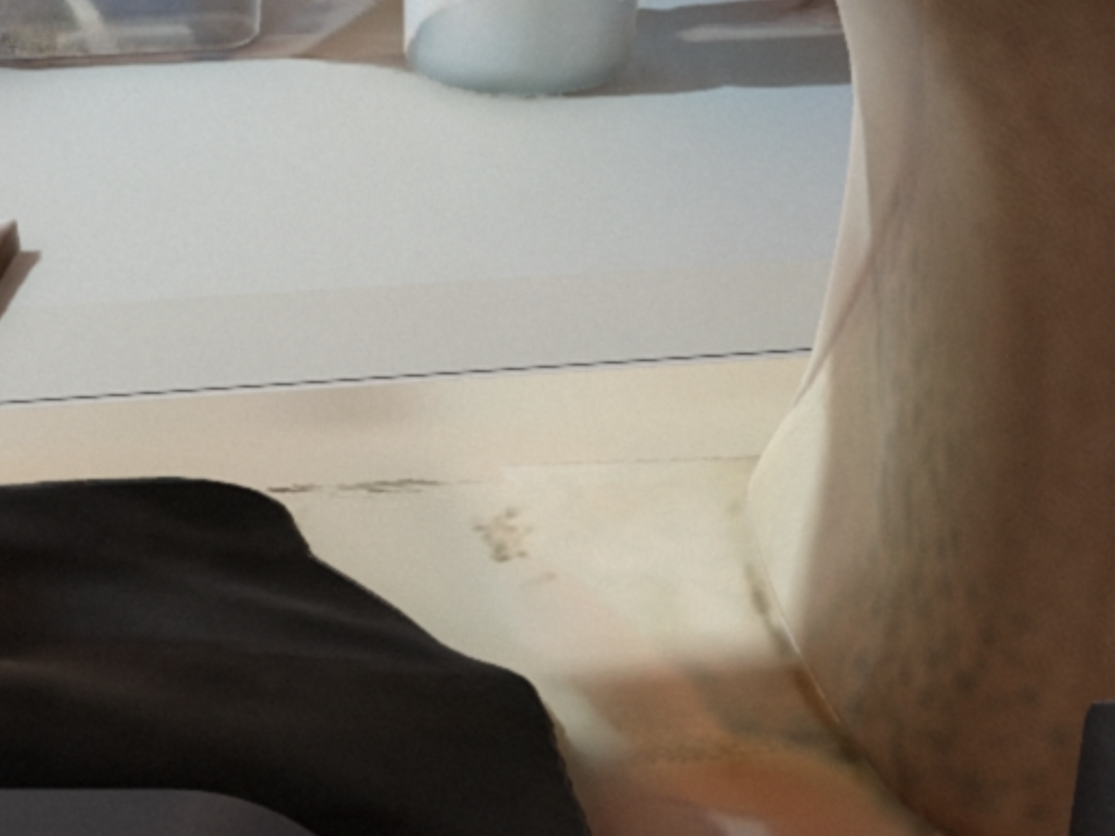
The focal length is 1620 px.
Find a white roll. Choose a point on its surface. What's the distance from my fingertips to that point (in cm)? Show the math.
Where the fingertips would meet: at (427, 784), depth ≈ 12.5 cm
White roll: at (543, 33), depth ≈ 43.3 cm
Ahead = object depth - fingertip depth = 43.3 - 12.5 = 30.8 cm
Right of the fingertips ≈ 3.3 cm
Down from the fingertips ≈ -16.7 cm
Distance = √(ahead² + right² + down²) = √(30.8² + 3.3² + (-16.7)²) = 35.2 cm
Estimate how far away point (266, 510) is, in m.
0.29
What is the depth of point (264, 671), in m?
0.22
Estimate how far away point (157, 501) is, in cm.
29.0
